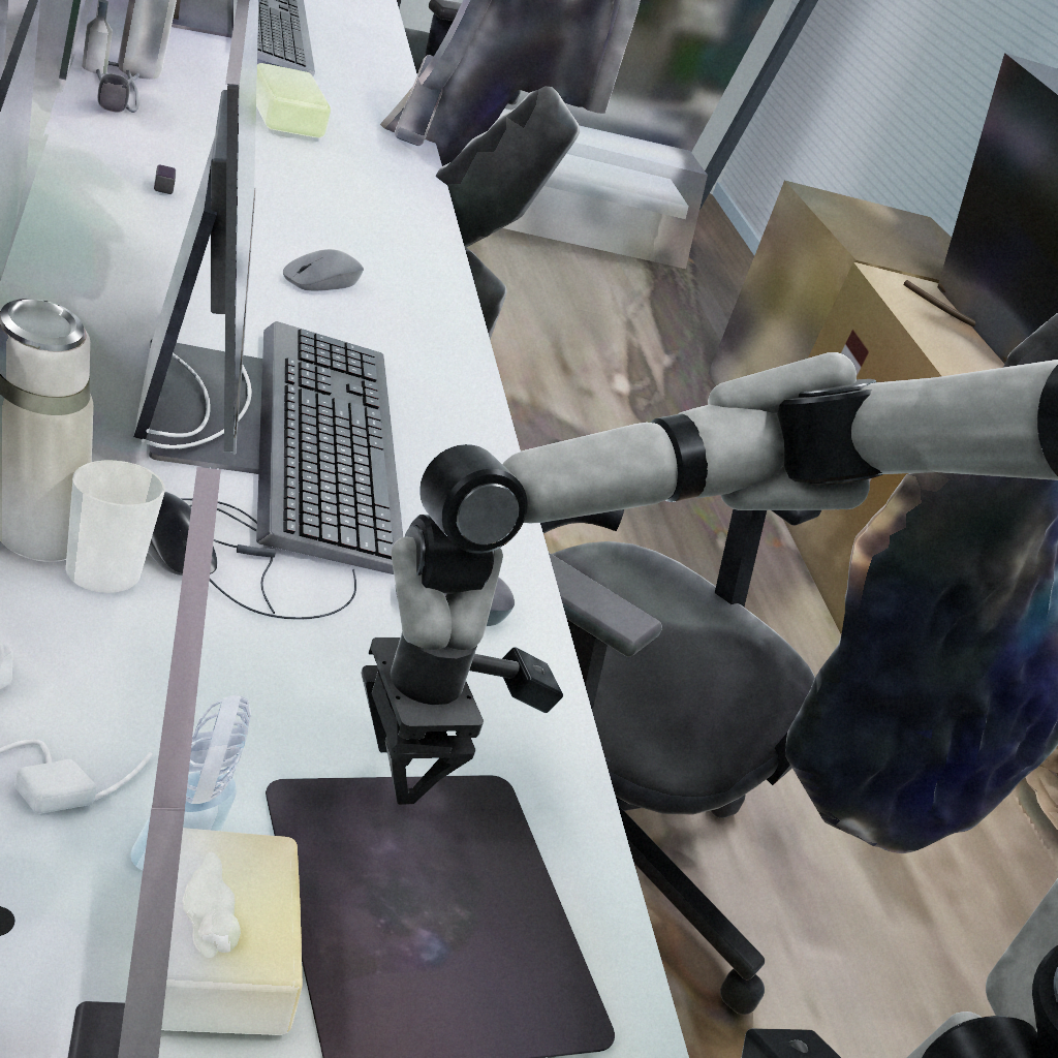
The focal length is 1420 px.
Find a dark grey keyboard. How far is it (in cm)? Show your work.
Location: (338, 437)
Opposite edges: (259, 445), (393, 449)
Size in pixels = √((393 − 259)² + (449 − 445)²) = 134 px
Actual size ≈ 14.9 cm
Depth = focal length × actual size / size in pixels = 1420 × 14.9 / 134 = 157.9 cm
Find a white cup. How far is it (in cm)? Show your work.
Location: (106, 537)
Opposite edges: (110, 593), (120, 460)
Size in pixels = √((120 − 110)² + (593 − 460)²) = 133 px
Actual size ≈ 11.4 cm
Depth = focal length × actual size / size in pixels = 1420 × 11.4 / 133 = 121.7 cm
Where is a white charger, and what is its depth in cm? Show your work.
Location: (40, 785)
Opposite edges: (51, 762), (59, 809)
Size in pixels = √((59 − 51)² + (809 − 762)²) = 48 px
Actual size ≈ 3.5 cm
Depth = focal length × actual size / size in pixels = 1420 × 3.5 / 48 = 103.5 cm
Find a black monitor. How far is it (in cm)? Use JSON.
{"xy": [206, 387], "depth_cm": 153.4}
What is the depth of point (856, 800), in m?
1.69
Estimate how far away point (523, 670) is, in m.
1.10
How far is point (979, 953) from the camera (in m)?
2.35
